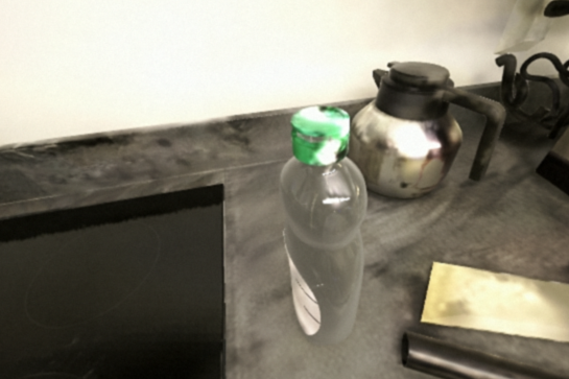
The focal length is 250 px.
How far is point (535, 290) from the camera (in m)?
0.277
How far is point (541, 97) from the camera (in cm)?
56.4
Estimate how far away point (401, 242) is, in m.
0.344
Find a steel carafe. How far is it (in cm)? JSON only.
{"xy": [418, 123], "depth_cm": 34.5}
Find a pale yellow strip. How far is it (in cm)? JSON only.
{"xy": [513, 314], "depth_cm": 25.9}
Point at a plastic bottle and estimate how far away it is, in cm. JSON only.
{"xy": [336, 192], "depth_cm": 13.0}
